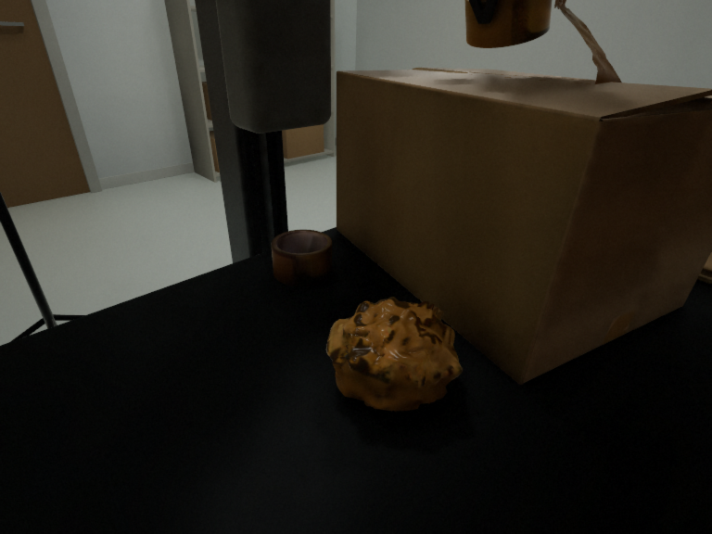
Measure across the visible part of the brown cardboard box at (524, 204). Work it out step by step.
Real size ≈ 32.4 cm
Edge pixels: (524, 72), (524, 382)
Size in pixels = 382 - 72 = 310 px
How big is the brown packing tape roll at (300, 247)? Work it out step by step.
Real size ≈ 8.0 cm
Edge pixels: (272, 258), (331, 258)
Size in pixels = 331 - 272 = 59 px
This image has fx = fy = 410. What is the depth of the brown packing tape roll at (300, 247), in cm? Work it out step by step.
Depth = focal length · real size / size in pixels = 410 · 8.0 / 59 = 55.6 cm
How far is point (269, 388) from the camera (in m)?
0.389
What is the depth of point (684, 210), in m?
0.398
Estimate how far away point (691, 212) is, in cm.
40.7
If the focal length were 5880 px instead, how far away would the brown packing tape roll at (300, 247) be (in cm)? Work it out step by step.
Depth = focal length · real size / size in pixels = 5880 · 8.0 / 59 = 797.3 cm
